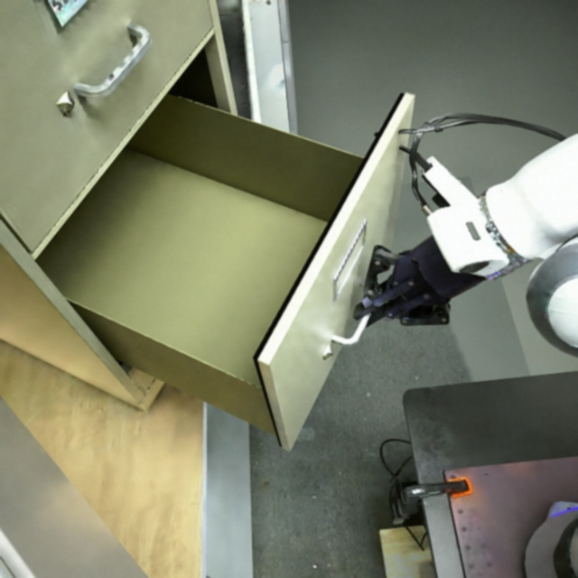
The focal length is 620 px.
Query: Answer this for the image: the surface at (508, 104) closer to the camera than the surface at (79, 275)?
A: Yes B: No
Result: B
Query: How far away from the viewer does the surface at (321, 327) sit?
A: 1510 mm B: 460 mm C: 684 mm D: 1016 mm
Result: C
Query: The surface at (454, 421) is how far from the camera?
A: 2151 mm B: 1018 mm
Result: B
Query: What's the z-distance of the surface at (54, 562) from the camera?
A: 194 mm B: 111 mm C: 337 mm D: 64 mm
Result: C
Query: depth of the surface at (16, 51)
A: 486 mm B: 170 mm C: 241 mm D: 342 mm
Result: A
